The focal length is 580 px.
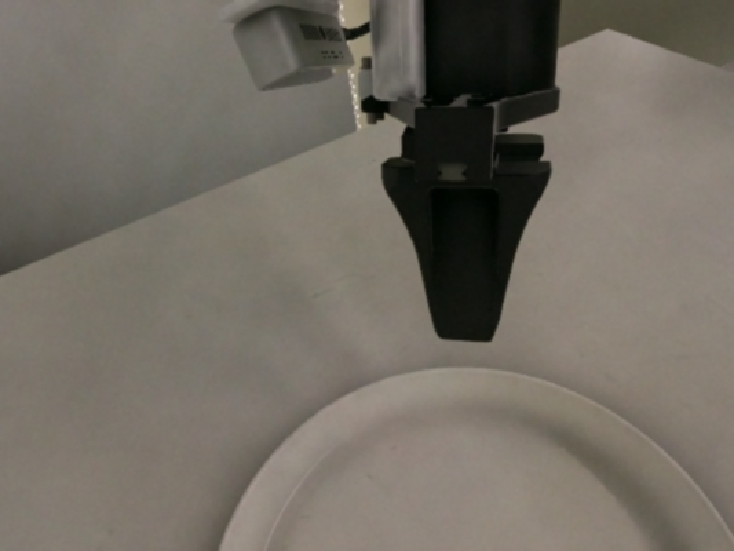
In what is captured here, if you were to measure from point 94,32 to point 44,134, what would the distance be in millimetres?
99

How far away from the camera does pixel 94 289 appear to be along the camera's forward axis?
1.220 feet

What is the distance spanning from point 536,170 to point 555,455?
130mm

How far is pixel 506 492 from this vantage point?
239 mm

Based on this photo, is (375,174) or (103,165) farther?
(103,165)

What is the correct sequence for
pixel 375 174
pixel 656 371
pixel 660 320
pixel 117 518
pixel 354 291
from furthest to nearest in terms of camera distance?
pixel 375 174 → pixel 354 291 → pixel 660 320 → pixel 656 371 → pixel 117 518

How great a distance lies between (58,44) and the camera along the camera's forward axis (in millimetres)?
471

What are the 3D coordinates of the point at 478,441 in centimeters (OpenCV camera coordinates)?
(4.9, 7.3, 25.8)

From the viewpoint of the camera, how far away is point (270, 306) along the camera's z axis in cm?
34.0

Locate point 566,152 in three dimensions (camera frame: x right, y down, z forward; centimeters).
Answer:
(14.1, -8.7, 41.3)

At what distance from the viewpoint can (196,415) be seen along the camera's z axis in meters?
0.291

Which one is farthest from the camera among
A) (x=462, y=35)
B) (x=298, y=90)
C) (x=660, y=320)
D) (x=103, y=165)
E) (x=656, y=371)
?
(x=298, y=90)

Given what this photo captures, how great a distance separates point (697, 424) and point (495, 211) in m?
0.141

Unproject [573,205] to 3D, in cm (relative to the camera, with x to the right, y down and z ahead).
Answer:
(13.0, -4.4, 37.1)

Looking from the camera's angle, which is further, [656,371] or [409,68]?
[656,371]

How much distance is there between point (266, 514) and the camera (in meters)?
0.239

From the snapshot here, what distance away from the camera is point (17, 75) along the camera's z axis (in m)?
0.469

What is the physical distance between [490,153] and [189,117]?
47.6 cm

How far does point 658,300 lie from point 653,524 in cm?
12.4

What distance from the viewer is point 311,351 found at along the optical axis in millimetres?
312

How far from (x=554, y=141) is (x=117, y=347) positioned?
326mm

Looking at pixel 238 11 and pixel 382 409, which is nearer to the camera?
pixel 238 11

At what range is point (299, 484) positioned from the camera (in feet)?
0.825
